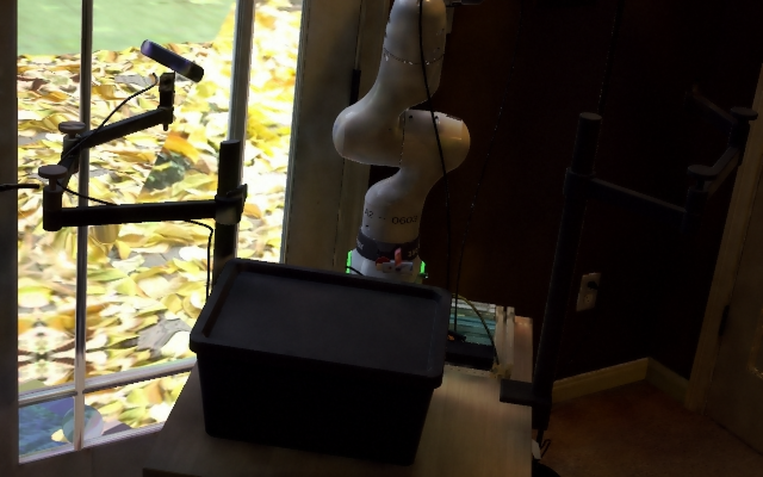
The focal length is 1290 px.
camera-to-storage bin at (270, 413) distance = 2.1 m.
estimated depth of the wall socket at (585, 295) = 3.7 m.
